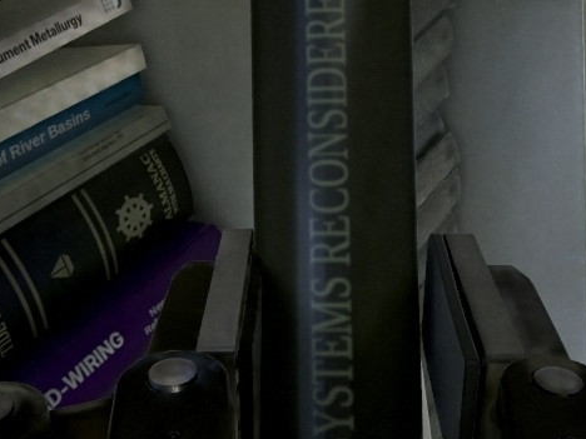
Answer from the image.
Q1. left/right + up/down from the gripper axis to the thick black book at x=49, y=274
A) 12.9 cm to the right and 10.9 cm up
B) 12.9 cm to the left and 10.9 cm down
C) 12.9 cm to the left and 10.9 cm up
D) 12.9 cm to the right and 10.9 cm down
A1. B

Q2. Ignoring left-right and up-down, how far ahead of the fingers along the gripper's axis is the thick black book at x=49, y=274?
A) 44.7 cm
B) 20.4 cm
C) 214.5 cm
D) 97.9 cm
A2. B

